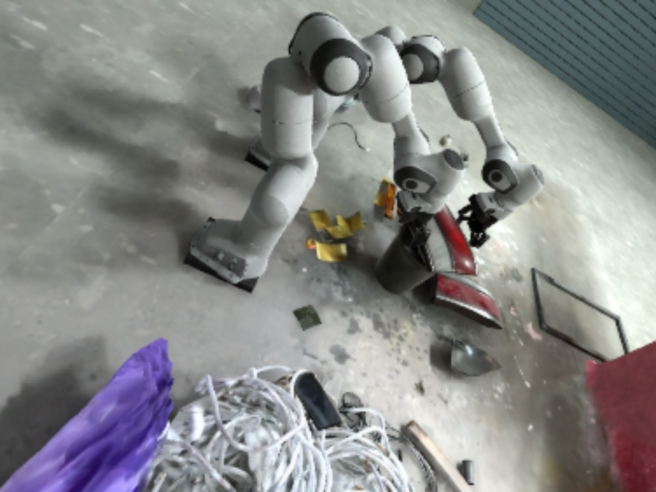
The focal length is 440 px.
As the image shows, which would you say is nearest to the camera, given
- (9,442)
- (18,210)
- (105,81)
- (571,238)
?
(9,442)

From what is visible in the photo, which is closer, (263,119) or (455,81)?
(263,119)

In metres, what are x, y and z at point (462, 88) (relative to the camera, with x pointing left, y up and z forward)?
(-0.379, 0.428, 1.172)

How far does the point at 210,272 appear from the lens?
1.260 metres

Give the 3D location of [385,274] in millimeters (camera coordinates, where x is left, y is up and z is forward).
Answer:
(-216, -94, 1497)

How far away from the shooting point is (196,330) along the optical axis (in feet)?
3.816

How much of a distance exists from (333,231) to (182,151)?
1.850 feet

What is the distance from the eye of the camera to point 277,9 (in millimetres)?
2365

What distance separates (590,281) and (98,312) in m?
2.265

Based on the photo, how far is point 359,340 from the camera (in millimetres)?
1364

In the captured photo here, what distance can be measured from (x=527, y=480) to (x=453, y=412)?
0.312 meters

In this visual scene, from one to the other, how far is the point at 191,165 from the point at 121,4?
2.714 feet

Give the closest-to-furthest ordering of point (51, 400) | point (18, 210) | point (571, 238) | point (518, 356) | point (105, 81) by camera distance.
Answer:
point (51, 400), point (18, 210), point (105, 81), point (518, 356), point (571, 238)

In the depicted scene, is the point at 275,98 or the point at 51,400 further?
the point at 51,400

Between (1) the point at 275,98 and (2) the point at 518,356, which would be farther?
(2) the point at 518,356

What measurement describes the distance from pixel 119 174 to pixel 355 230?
773 mm

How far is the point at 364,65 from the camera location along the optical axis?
0.825 meters

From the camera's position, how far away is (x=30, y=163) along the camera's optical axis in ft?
4.052

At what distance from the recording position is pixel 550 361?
1.713m

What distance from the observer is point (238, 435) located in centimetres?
92.5

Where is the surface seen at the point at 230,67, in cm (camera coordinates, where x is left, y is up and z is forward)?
(38.2, 74.2, 188.0)

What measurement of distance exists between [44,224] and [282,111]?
691 mm

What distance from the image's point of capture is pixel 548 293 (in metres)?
1.992
